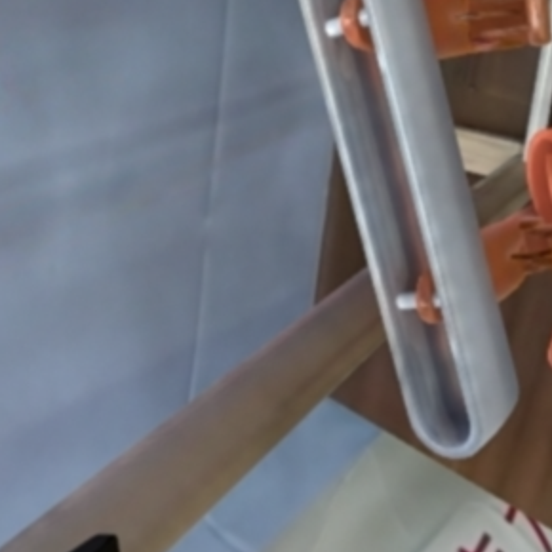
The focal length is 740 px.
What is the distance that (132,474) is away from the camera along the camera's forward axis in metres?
0.221

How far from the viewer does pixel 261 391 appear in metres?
0.254

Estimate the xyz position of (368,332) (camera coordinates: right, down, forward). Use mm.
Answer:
(36, 21, 289)

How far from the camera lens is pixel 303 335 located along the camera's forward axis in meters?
0.284

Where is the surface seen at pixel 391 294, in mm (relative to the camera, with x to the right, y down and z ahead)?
(23, 3, 144)

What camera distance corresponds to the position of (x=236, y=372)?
26.3 centimetres

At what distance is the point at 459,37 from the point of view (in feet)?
0.510

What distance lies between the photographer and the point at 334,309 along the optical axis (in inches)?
11.85

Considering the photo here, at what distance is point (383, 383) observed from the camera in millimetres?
674

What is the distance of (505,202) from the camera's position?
1.342 ft

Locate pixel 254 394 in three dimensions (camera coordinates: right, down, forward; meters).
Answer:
(-0.006, 0.038, 0.252)

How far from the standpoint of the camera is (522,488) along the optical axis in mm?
610
